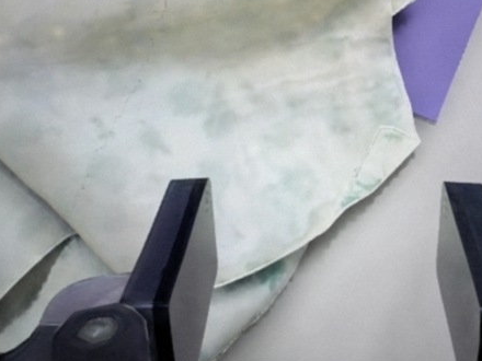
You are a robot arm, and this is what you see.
Operator: Along the approach vector, what's the offset from the TCP to the surface at (x=100, y=54)?
Robot: 0.100 meters
Operator: Which way is the surface at (x=351, y=18) from the hand, and how far along each of the hand's axes?
Robot: 0.008 meters right / 0.000 meters up / 0.128 meters forward
Operator: Is the surface at (x=100, y=54) on the left or right of the gripper as seen in the photo?
Robot: left
Operator: What's the straight-line gap from fingertip to the surface at (x=70, y=107)?
Robot: 0.125 meters
